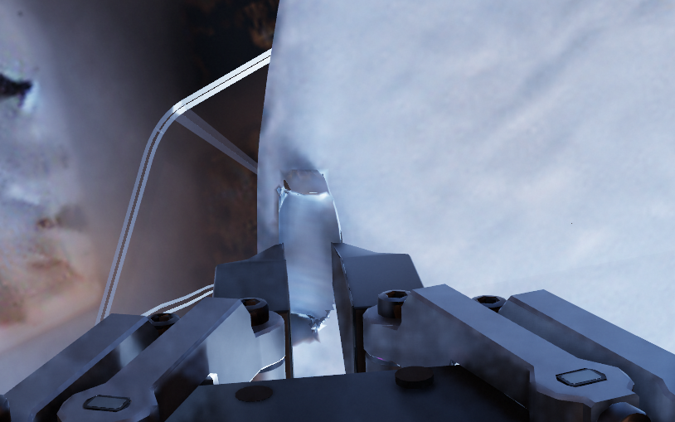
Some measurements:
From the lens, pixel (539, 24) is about 23.0 centimeters away.
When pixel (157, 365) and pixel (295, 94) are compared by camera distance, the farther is pixel (295, 94).
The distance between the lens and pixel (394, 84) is 22.6 centimeters.
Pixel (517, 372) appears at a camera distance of 13.2 centimeters.
